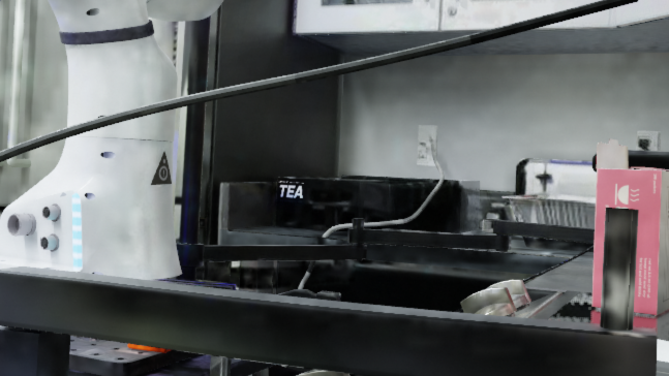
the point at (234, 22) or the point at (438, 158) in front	the point at (234, 22)
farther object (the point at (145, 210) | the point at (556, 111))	the point at (556, 111)
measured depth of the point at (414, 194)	2.05 m
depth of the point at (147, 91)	0.85 m
